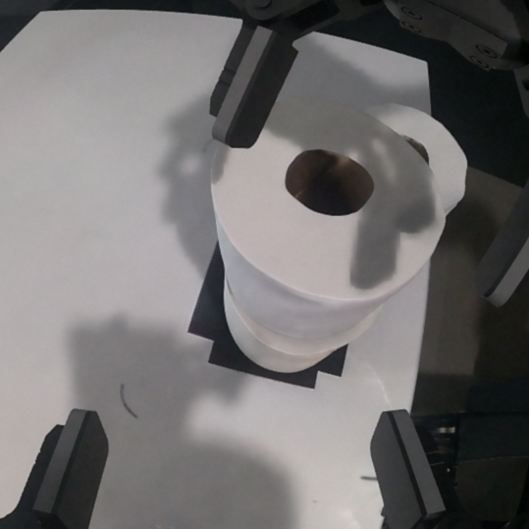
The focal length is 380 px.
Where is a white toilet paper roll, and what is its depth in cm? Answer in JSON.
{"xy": [366, 225], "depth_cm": 18.1}
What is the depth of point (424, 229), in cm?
18.0
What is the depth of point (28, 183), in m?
0.44
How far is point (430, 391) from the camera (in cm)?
101.2
